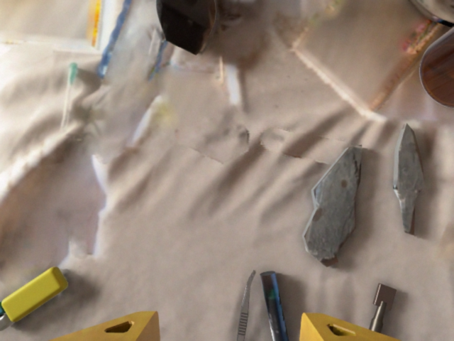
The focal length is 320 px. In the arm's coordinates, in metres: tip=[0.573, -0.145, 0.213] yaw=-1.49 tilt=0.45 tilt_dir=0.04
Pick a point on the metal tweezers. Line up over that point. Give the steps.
Metal tweezers: at (245, 316)
Where the gripper would land: (223, 244)
Error right in the image ≈ 0.017 m
Error up in the image ≈ -0.057 m
Image right, in the arm's axes = (cos(yaw), sin(yaw)) = (cos(-1.49), sin(-1.49)) = (0.081, -0.997)
Image up, in the arm's axes = (-sin(yaw), cos(yaw)) = (0.997, 0.081)
Move = error right · image right + error up · image up = 0.017 · (0.081, -0.997) + (-0.057) · (0.997, 0.081) = (-0.055, -0.022) m
New position = tip + move = (0.573, -0.145) + (-0.055, -0.022) = (0.518, -0.167) m
Distance to move = √((-0.055)² + (-0.022)²) = 0.059 m
Lined up to begin with (within 0.02 m)? 0.059 ≥ 0.02, so no
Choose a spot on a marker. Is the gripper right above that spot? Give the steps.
Marker: at (271, 298)
Where the gripper would land: (223, 244)
Error right in the image ≈ 0.038 m
Error up in the image ≈ -0.040 m
Image right, in the arm's axes = (cos(yaw), sin(yaw)) = (cos(-1.49), sin(-1.49)) = (0.081, -0.997)
Image up, in the arm's axes = (-sin(yaw), cos(yaw)) = (0.997, 0.081)
Move = error right · image right + error up · image up = 0.038 · (0.081, -0.997) + (-0.040) · (0.997, 0.081) = (-0.037, -0.041) m
New position = tip + move = (0.573, -0.145) + (-0.037, -0.041) = (0.536, -0.186) m
Distance to move = √((-0.037)² + (-0.041)²) = 0.055 m
Lined up (within 0.02 m)? 0.055 ≥ 0.02, so no
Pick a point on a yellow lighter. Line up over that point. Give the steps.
Yellow lighter: at (18, 302)
Where the gripper would land: (223, 244)
Error right in the image ≈ -0.163 m
Error up in the image ≈ -0.045 m
Image right, in the arm's axes = (cos(yaw), sin(yaw)) = (cos(-1.49), sin(-1.49)) = (0.081, -0.997)
Image up, in the arm's axes = (-sin(yaw), cos(yaw)) = (0.997, 0.081)
Move = error right · image right + error up · image up = -0.163 · (0.081, -0.997) + (-0.045) · (0.997, 0.081) = (-0.058, 0.159) m
New position = tip + move = (0.573, -0.145) + (-0.058, 0.159) = (0.515, 0.014) m
Distance to move = √((-0.058)² + 0.159²) = 0.169 m
Lined up to begin with (within 0.02 m)? 0.169 ≥ 0.02, so no
